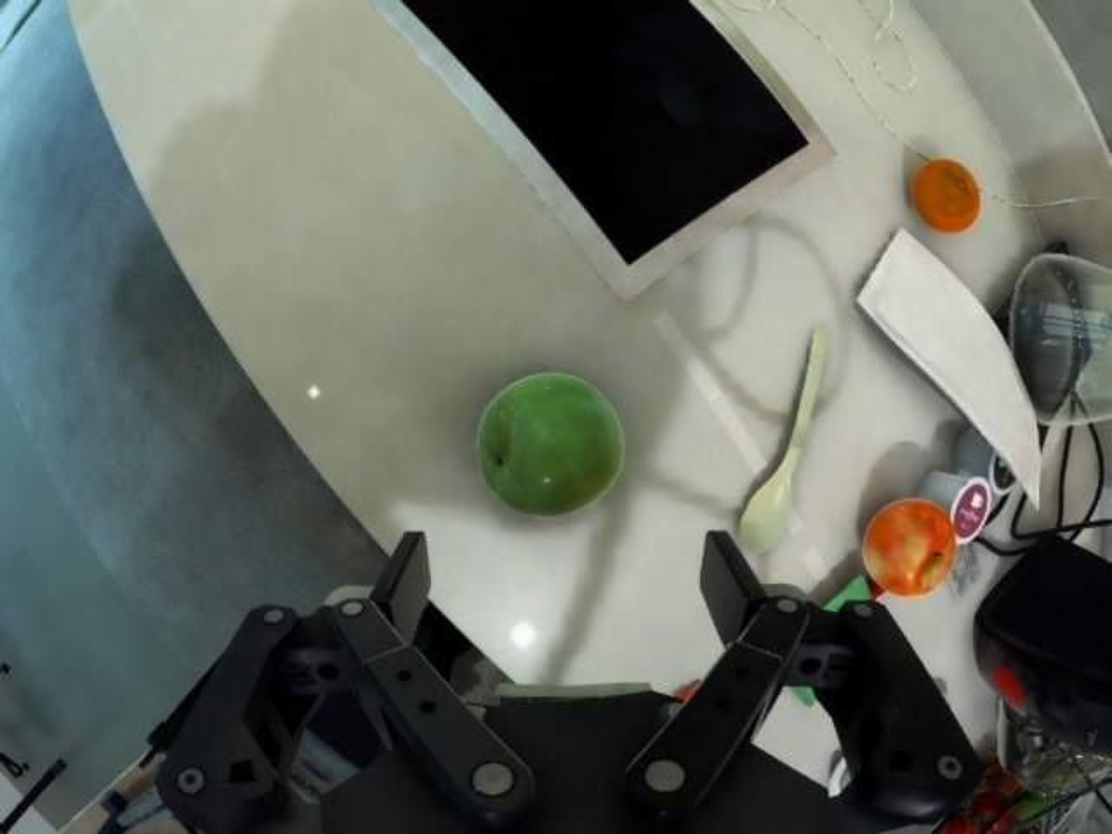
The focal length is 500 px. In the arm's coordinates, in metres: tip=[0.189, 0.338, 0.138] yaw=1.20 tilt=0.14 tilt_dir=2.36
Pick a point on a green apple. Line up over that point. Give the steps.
Green apple: at (539, 459)
Going straight down, the gripper lands at: (555, 488)
Gap right in the image ≈ -0.007 m
Gap up in the image ≈ 0.013 m
Image right, in the arm's axes = (cos(yaw), sin(yaw)) = (cos(1.20), sin(1.20)) = (0.362, 0.932)
Image up, in the arm's axes = (-sin(yaw), cos(yaw)) = (-0.932, 0.362)
Move = gap right × image right + gap up × image up = -0.007 × (0.362, 0.932) + 0.013 × (-0.932, 0.362) = (-0.015, -0.002) m
Target = tip + move = (0.189, 0.338) + (-0.015, -0.002) = (0.174, 0.336) m
Length of the move = √((-0.015)² + (-0.002)²) = 0.015 m
Lined up before the move (within 0.02 m)? 0.015 < 0.02, so yes
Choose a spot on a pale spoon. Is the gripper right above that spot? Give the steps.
Pale spoon: at (774, 494)
Going straight down, the gripper lands at: (555, 488)
Gap right in the image ≈ 0.141 m
Gap up in the image ≈ -0.029 m
Image right, in the arm's axes = (cos(yaw), sin(yaw)) = (cos(1.20), sin(1.20)) = (0.362, 0.932)
Image up, in the arm's axes = (-sin(yaw), cos(yaw)) = (-0.932, 0.362)
Move = gap right × image right + gap up × image up = 0.141 × (0.362, 0.932) + (-0.029) × (-0.932, 0.362) = (0.078, 0.121) m
Target = tip + move = (0.189, 0.338) + (0.078, 0.121) = (0.267, 0.459) m
Length of the move = √(0.078² + 0.121²) = 0.144 m
Lined up (within 0.02 m)? 0.144 ≥ 0.02, so no
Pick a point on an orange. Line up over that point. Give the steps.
Orange: at (953, 207)
Going straight down, the gripper lands at: (555, 488)
Gap right in the image ≈ 0.261 m
Gap up in the image ≈ 0.165 m
Image right, in the arm's axes = (cos(yaw), sin(yaw)) = (cos(1.20), sin(1.20)) = (0.362, 0.932)
Image up, in the arm's axes = (-sin(yaw), cos(yaw)) = (-0.932, 0.362)
Move = gap right × image right + gap up × image up = 0.261 × (0.362, 0.932) + 0.165 × (-0.932, 0.362) = (-0.059, 0.303) m
Target = tip + move = (0.189, 0.338) + (-0.059, 0.303) = (0.130, 0.641) m
Length of the move = √((-0.059)² + 0.303²) = 0.309 m
Lined up before the move (within 0.02 m)? 0.309 ≥ 0.02, so no
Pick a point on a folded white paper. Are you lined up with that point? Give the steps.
Folded white paper: at (965, 362)
Going straight down, the gripper lands at: (555, 488)
Gap right in the image ≈ 0.280 m
Gap up in the image ≈ 0.062 m
Image right, in the arm's axes = (cos(yaw), sin(yaw)) = (cos(1.20), sin(1.20)) = (0.362, 0.932)
Image up, in the arm's axes = (-sin(yaw), cos(yaw)) = (-0.932, 0.362)
Move = gap right × image right + gap up × image up = 0.280 × (0.362, 0.932) + 0.062 × (-0.932, 0.362) = (0.044, 0.283) m
Target = tip + move = (0.189, 0.338) + (0.044, 0.283) = (0.233, 0.621) m
Length of the move = √(0.044² + 0.283²) = 0.286 m
Lined up (within 0.02 m)? 0.286 ≥ 0.02, so no
